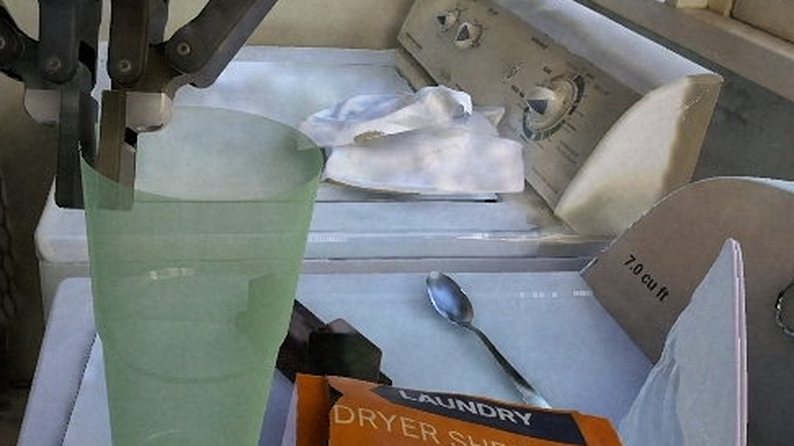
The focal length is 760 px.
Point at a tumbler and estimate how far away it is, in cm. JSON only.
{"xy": [175, 303], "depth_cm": 22.9}
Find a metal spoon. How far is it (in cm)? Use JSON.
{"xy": [450, 307], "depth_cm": 68.9}
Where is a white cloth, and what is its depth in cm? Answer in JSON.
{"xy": [361, 128], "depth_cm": 90.0}
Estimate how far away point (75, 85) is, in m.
0.243
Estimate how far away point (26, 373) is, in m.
1.739
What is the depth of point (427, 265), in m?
0.820
